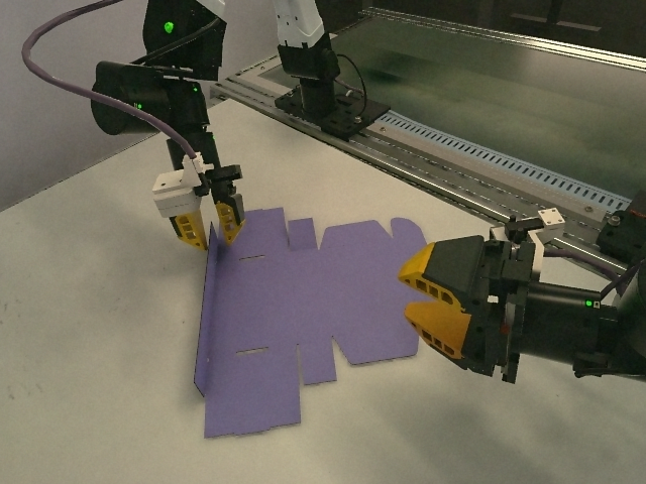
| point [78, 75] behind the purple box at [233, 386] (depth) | 32.1 centimetres |
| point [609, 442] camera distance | 37.2 centimetres |
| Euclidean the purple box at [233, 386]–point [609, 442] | 35.7 centimetres |
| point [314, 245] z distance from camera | 57.1 centimetres |
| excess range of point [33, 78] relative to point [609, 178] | 10.4 centimetres |
